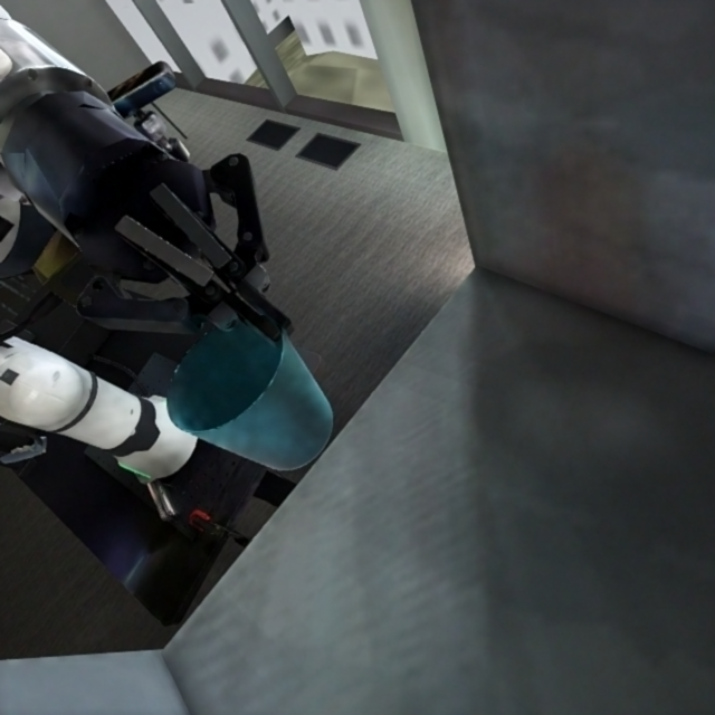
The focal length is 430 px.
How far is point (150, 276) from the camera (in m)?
0.24
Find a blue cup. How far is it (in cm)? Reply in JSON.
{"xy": [270, 417], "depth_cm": 22.6}
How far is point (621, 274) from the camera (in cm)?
16.6
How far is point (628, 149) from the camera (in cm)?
12.5
